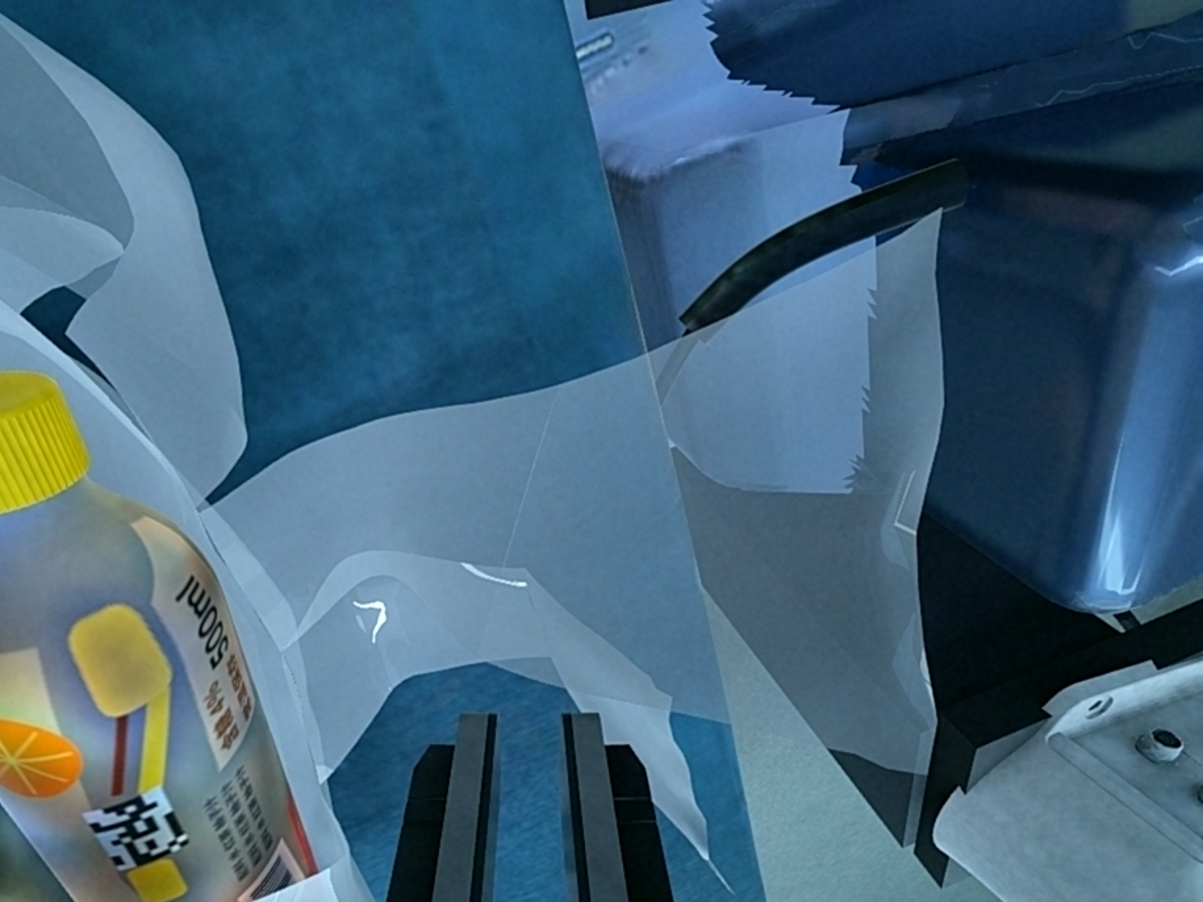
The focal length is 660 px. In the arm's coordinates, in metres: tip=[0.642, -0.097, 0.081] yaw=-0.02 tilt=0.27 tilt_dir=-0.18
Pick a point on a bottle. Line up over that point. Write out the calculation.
Bottle: at (196, 819)
Spot straight below the gripper: (440, 482)
Error right in the image: about -0.075 m
Error up in the image: about -0.054 m
Image right, in the arm's axes = (cos(yaw), sin(yaw)) = (cos(-0.02), sin(-0.02)) = (1.000, -0.020)
Image up, in the arm's axes = (-sin(yaw), cos(yaw)) = (0.020, 1.000)
Move = error right * image right + error up * image up = -0.075 * (1.000, -0.020) + (-0.054) * (0.020, 1.000) = (-0.076, -0.052) m
Target = tip + move = (0.642, -0.097) + (-0.076, -0.052) = (0.566, -0.149) m
Length of the move = sqrt((-0.076)^2 + (-0.052)^2) = 0.092 m
Lined up already (within 0.02 m)? 0.092 >= 0.02, so no
